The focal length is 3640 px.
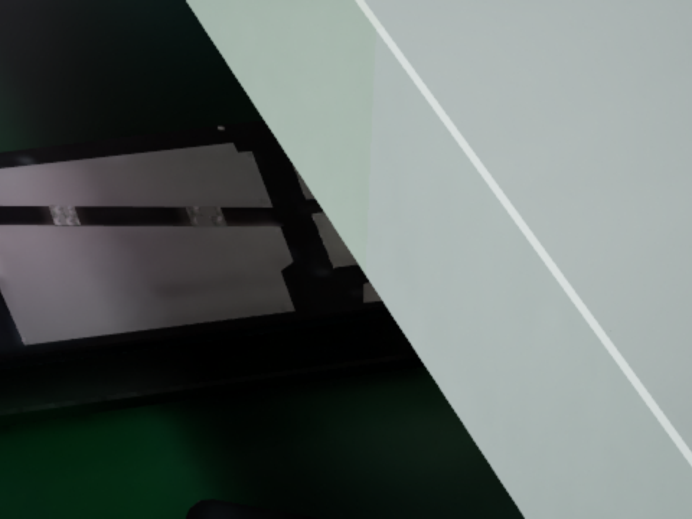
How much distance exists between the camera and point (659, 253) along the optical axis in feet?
2.69

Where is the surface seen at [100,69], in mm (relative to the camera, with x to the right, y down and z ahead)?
(-120, -92, 1773)

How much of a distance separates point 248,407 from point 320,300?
0.184 feet

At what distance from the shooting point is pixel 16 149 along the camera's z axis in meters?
1.72

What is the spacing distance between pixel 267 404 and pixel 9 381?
11.1 centimetres

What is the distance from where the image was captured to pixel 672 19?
2.950ft

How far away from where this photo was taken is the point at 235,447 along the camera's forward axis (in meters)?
1.54

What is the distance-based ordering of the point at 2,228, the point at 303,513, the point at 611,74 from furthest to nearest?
the point at 2,228, the point at 303,513, the point at 611,74

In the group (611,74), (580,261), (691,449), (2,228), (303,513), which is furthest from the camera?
(2,228)

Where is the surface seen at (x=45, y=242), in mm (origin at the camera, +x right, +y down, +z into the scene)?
(-132, -7, 1602)

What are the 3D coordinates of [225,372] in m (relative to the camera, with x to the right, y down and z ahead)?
(-0.052, 0.049, 1.570)

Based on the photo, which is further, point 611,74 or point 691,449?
point 611,74

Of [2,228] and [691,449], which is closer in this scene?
[691,449]

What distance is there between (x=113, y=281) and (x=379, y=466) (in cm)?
14.6

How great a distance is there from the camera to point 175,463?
60.37 inches

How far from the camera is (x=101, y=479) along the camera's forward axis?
1524mm

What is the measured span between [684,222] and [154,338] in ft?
2.42

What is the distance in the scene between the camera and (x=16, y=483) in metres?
1.52

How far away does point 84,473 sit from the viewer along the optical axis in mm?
1526

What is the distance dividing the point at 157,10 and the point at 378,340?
297 mm

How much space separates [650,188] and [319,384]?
747 millimetres

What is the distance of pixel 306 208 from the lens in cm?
162.9

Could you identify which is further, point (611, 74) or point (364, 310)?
point (364, 310)
